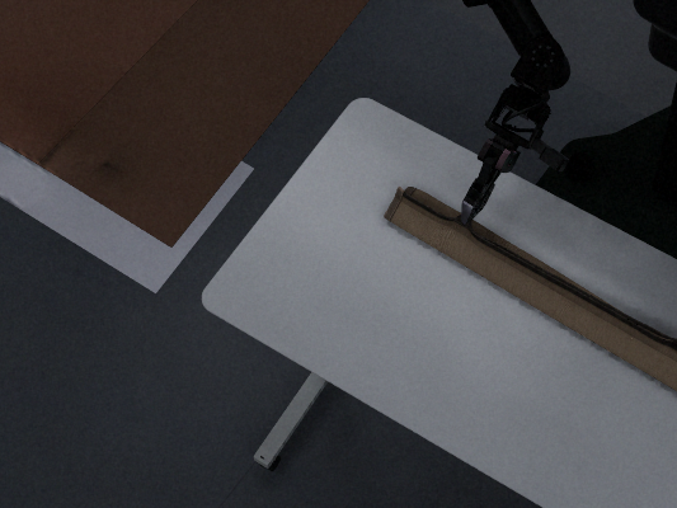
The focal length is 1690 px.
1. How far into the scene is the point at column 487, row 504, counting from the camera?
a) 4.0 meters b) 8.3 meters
a)
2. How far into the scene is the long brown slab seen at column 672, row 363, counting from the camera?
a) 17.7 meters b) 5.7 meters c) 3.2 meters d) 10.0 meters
c)
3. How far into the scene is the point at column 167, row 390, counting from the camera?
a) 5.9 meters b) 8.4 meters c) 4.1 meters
c)
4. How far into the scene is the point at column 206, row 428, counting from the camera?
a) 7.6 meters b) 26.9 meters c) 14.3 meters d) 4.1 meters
d)
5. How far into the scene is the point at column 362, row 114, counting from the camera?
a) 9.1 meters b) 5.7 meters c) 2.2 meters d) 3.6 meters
d)
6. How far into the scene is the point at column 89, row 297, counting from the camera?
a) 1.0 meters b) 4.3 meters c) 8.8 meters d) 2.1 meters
b)
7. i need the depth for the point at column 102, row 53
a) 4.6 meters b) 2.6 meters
a)
